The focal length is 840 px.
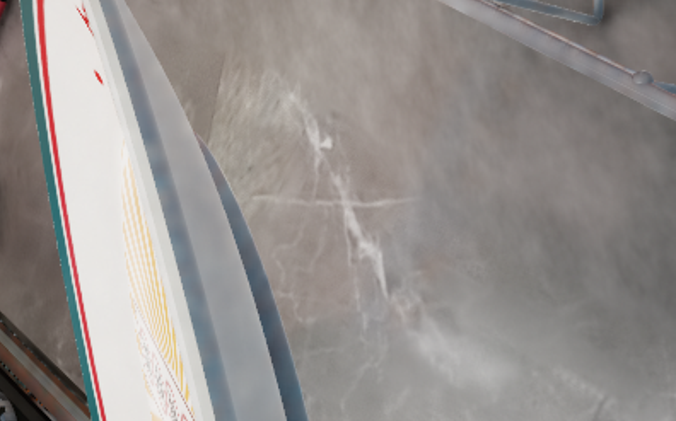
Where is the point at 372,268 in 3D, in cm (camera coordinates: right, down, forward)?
(1.6, 2.7, 39.2)

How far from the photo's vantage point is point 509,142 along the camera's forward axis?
35.8 cm

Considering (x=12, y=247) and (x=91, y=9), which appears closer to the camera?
(x=91, y=9)

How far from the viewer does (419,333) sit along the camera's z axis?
37.1cm

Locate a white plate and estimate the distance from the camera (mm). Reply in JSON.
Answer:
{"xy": [173, 265], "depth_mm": 65}

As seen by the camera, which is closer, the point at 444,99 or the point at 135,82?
the point at 135,82

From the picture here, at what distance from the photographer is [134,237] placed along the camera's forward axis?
0.161m

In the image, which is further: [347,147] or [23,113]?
[23,113]

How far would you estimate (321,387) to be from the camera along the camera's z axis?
1.311 feet

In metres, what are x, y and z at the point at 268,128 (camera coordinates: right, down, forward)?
(-0.036, -0.043, 0.448)

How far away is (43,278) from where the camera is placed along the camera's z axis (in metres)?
0.553

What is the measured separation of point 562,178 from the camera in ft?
1.115

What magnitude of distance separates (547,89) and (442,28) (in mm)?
64

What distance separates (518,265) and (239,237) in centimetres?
25.3

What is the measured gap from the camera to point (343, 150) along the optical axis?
41.4 centimetres

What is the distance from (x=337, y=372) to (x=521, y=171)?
12.9 cm

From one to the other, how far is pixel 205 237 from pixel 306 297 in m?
0.340

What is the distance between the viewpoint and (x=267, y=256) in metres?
0.435
